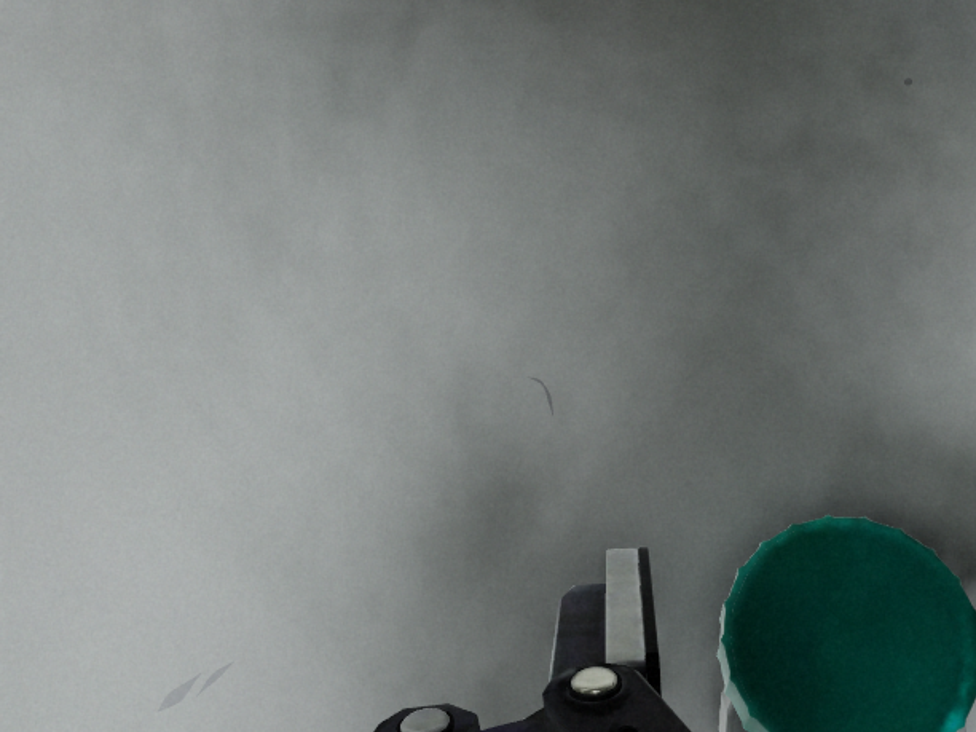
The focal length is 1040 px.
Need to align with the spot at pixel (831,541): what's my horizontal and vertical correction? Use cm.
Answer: I'd say 0.3 centimetres to the right and 0.6 centimetres up.
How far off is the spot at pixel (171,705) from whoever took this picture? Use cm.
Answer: It's 18.5 centimetres away.
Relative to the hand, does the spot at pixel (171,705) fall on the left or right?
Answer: Pretty sure it's left.
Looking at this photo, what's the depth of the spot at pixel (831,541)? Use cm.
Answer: Somewhere near 16.9 centimetres.
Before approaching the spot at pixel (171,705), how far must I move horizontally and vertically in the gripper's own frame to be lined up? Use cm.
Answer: In the gripper's frame, pointing the fingers straight at the spot at pixel (171,705) calls for a shift of 11.2 centimetres to the left and 2.8 centimetres down.
